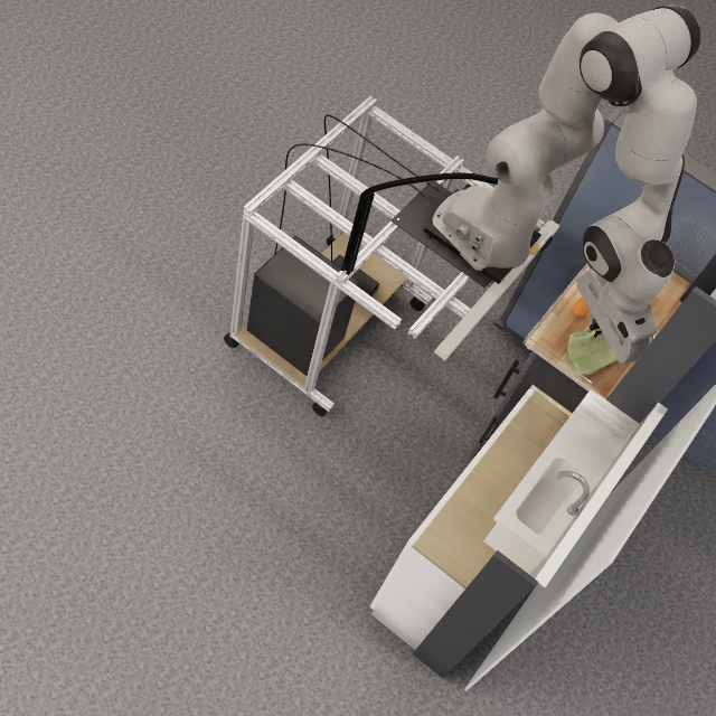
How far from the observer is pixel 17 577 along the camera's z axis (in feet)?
7.780

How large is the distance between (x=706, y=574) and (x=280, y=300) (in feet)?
4.225

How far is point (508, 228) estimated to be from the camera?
215.3cm

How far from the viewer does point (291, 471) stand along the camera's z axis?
261.0 centimetres

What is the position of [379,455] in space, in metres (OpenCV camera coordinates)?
(0.056, 0.251, 2.671)

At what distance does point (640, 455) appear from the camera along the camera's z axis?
2.796 metres

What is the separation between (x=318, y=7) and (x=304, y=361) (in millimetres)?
1448

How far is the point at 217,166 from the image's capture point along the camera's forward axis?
3052 millimetres

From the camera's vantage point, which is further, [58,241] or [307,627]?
[58,241]

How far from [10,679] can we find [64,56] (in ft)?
6.092

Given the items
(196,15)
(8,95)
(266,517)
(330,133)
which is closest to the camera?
(330,133)

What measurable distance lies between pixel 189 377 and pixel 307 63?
3.937ft

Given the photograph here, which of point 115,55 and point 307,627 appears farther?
point 115,55

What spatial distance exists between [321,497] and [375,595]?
0.277 m

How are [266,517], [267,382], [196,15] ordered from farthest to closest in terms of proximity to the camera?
[196,15], [267,382], [266,517]

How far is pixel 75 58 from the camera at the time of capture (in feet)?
10.397

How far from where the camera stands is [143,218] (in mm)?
2918

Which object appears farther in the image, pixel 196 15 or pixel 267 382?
pixel 196 15

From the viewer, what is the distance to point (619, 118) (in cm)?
223.0

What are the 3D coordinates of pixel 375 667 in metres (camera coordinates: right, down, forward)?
(0.040, 0.714, 2.402)

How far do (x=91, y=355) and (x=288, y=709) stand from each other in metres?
1.018

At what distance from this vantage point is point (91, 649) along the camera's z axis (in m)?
2.320

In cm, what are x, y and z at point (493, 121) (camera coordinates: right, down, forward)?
(43.4, -75.5, 332.1)
